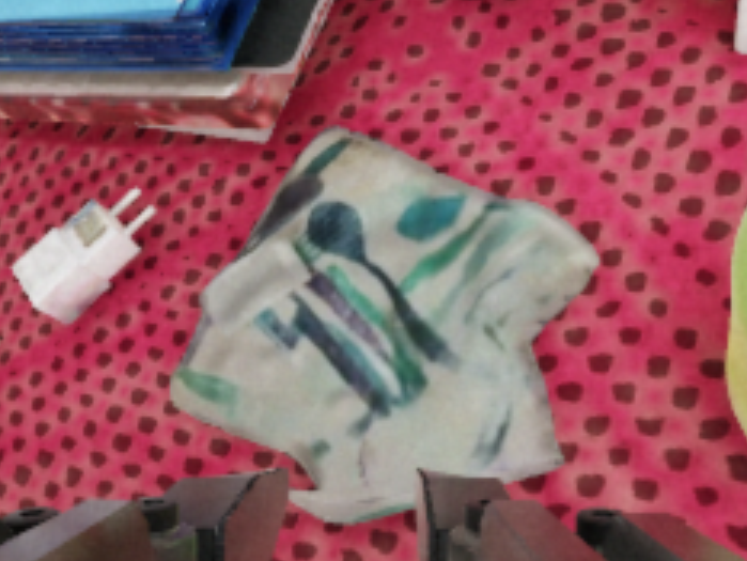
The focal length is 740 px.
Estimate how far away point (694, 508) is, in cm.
22.7
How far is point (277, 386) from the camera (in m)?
0.289
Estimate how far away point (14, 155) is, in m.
0.432
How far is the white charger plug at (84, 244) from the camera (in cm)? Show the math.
Real span ≈ 3.5 cm
Opposite edges: (64, 224), (115, 275)
Apparent span = √((115 − 64)² + (275 − 224)²) = 72 px
Depth = focal length × real span / apparent span = 740 × 3.5 / 72 = 36.0 cm
